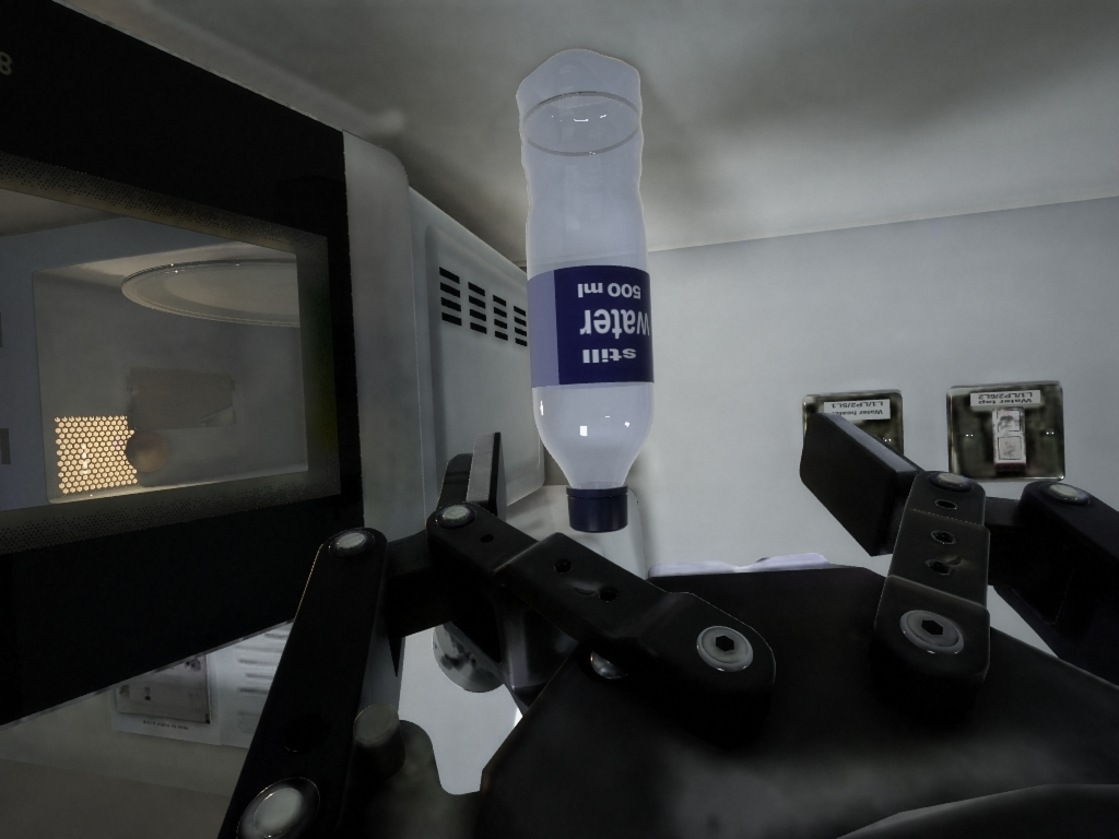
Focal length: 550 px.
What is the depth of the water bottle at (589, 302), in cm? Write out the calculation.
Physical size ≈ 19.8 cm
Endpoints: (576, 49), (599, 489)
Size in the image = √((599 - 576)² + (489 - 49)²) = 441 px
Distance from the camera = focal length × physical size / size in the image = 550 × 19.8 / 441 = 24.7 cm
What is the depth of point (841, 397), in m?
0.519
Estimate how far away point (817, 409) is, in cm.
52.4
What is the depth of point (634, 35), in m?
0.242
